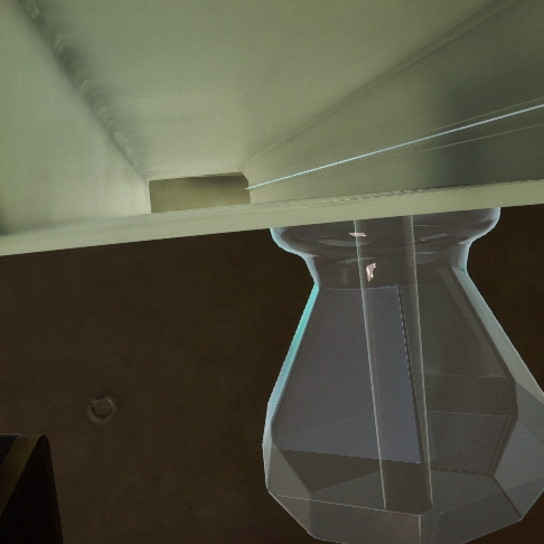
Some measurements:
For alignment with point (x=292, y=20), how should the TCP move sideways and vertically in the tool frame, in inches? Leave out the unit. Use signs: + is right and down.
(-0.2, -1.6)
How much approach distance remains between the fingertips and point (x=292, y=20), in inches? Leave out the unit.
1.3
